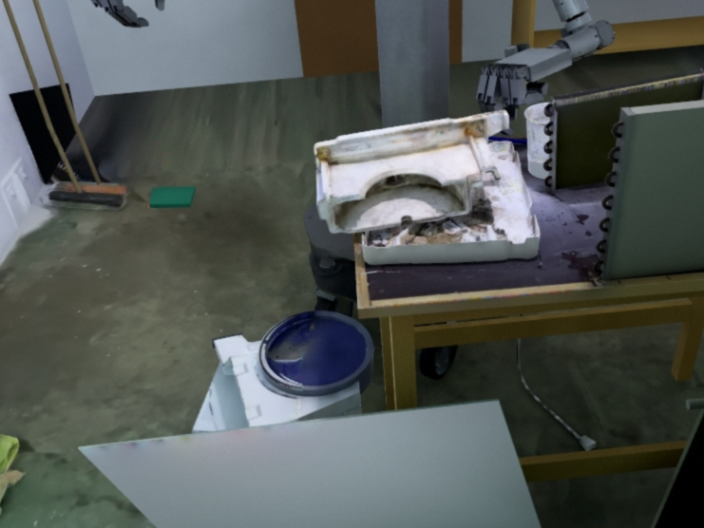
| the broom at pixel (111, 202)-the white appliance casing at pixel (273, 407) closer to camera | The white appliance casing. |
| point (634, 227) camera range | 1.18 m. |
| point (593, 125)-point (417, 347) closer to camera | Point (593, 125). |
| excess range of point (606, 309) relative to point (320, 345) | 0.30 m. |
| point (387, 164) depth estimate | 1.41 m. |
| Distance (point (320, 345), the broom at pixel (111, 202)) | 1.80 m. |
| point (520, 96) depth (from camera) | 1.52 m. |
